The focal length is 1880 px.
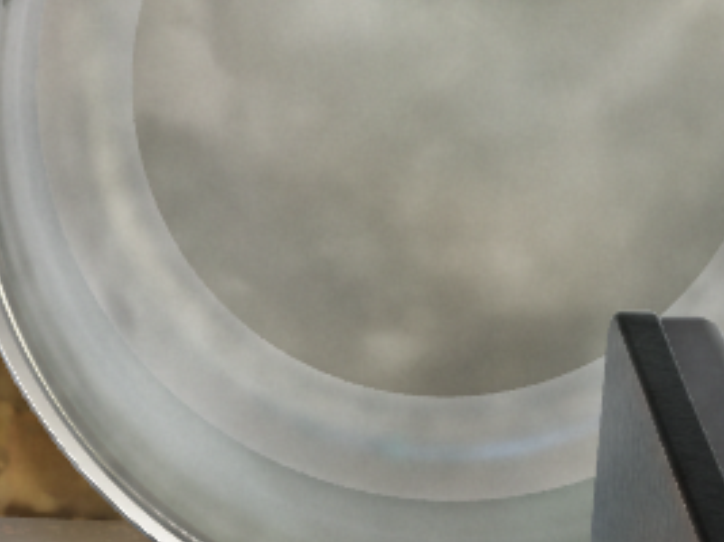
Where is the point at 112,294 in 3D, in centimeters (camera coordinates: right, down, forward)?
(-3.6, 0.3, 27.2)

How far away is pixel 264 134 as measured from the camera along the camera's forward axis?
27.6cm

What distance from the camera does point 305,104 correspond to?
0.275 m

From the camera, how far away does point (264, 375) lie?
0.281 metres

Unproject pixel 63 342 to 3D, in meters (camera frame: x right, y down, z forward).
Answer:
(-0.037, 0.009, 0.233)

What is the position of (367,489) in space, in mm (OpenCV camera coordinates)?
(1, 32, 274)

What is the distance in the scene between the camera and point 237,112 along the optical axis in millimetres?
275

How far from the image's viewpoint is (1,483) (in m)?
0.285

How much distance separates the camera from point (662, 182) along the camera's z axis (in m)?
0.280

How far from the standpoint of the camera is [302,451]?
27.7 cm

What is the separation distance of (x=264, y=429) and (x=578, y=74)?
0.069m

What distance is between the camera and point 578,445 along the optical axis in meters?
0.281

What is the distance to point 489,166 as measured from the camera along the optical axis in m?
0.278
